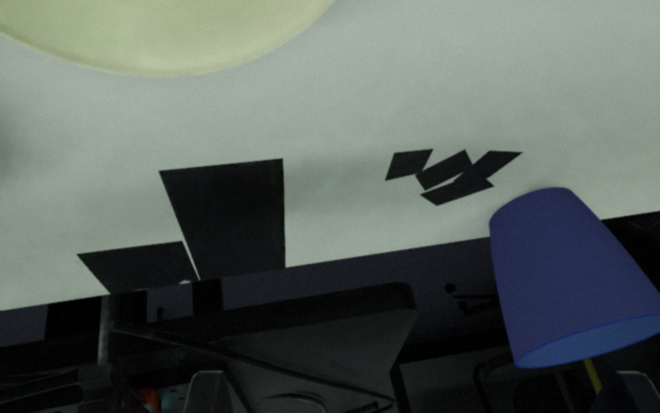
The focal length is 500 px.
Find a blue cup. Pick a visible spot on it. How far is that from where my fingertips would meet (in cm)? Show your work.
Where the fingertips would meet: pixel (407, 349), depth ≈ 12.5 cm
Blue cup: pixel (559, 311), depth ≈ 22.8 cm
Ahead = object depth − fingertip depth = 22.8 − 12.5 = 10.3 cm
Right of the fingertips ≈ 8.6 cm
Down from the fingertips ≈ 1.2 cm
Straight-line distance = √(ahead² + right² + down²) = √(10.3² + 8.6² + 1.2²) = 13.5 cm
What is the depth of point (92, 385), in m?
0.260
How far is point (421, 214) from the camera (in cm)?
27.0
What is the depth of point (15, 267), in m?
0.239
